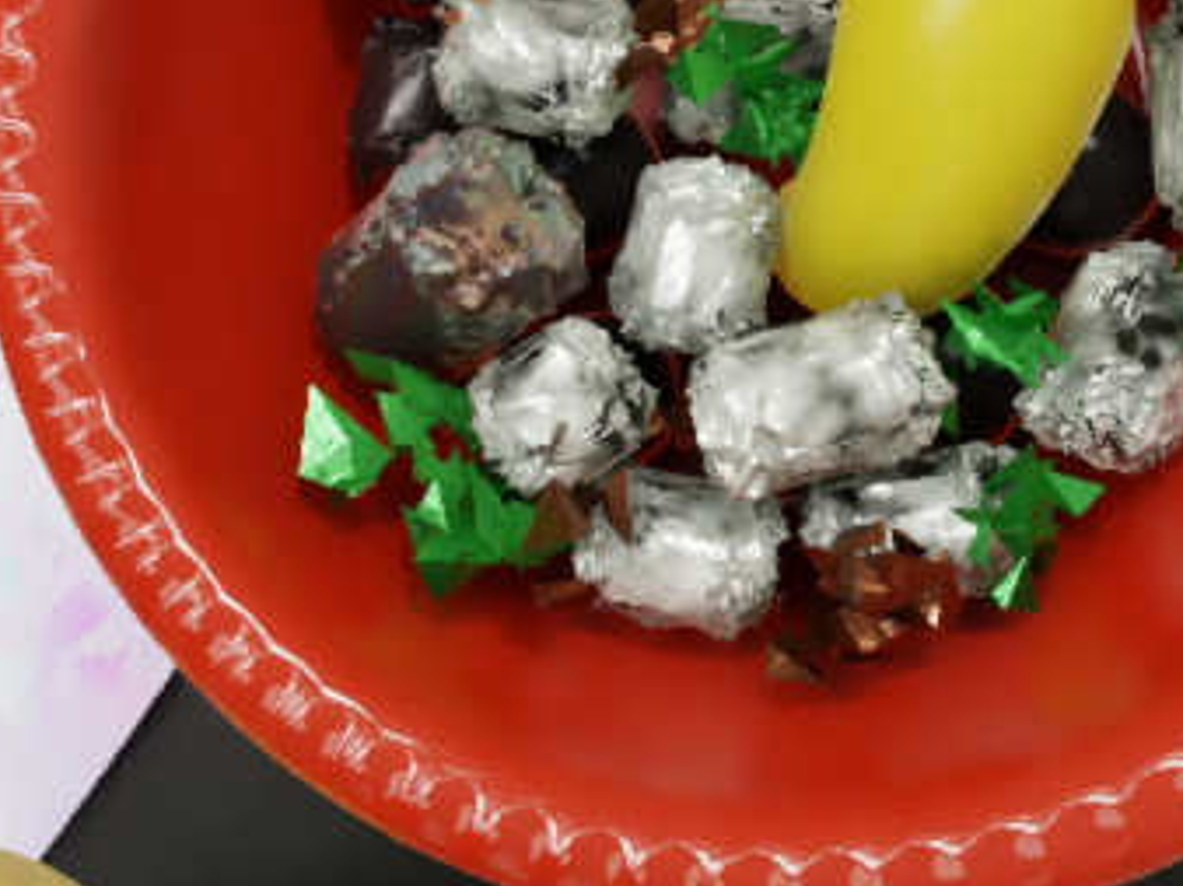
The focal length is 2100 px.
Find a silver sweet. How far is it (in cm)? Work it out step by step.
Pixel: (848, 358)
Edges: (697, 432), (937, 363)
Span in pixels = √((937 − 697)² + (432 − 363)²) = 250 px
Actual span ≈ 2.7 cm
Depth = focal length × actual span ÷ span in pixels = 2100 × 2.7 ÷ 250 = 22.7 cm
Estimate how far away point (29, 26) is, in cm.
23.4
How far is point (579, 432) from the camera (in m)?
0.234
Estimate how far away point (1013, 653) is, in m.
0.234
